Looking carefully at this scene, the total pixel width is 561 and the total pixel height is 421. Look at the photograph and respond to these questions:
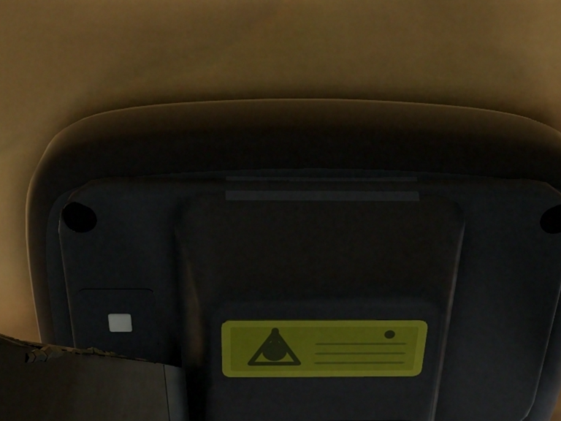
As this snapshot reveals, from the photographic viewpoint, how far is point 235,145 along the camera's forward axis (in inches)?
3.73

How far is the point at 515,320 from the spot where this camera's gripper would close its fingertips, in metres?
0.017

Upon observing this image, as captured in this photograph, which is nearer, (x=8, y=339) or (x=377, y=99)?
(x=8, y=339)

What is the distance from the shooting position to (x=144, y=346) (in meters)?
0.104

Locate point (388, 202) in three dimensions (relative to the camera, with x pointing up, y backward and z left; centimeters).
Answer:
(0.1, -9.4, -1.3)

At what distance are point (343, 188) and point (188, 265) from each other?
20 millimetres

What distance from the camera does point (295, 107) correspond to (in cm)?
10.1

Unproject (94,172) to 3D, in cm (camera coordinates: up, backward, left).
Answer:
(0.4, -9.5, 2.2)

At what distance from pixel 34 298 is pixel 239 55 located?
0.136 feet

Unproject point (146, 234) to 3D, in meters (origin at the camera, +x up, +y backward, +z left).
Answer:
(-0.003, -0.096, 0.016)

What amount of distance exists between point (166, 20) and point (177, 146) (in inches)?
0.75

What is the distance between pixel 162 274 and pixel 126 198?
11mm

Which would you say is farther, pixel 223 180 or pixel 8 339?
pixel 223 180

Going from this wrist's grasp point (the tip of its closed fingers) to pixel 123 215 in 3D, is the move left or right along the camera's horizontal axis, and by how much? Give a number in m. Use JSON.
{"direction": "left", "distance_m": 0.032}

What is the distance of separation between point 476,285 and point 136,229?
43 mm

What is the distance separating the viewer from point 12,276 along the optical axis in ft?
0.403

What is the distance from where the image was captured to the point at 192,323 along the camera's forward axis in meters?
0.096

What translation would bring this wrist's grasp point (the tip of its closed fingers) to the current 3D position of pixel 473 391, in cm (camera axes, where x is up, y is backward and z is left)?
(-0.7, -0.8, -1.3)

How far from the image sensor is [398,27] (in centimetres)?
10.5

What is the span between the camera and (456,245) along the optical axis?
9.4 centimetres

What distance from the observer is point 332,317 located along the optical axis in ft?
0.295

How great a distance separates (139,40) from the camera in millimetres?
105

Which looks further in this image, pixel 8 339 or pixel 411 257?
pixel 411 257
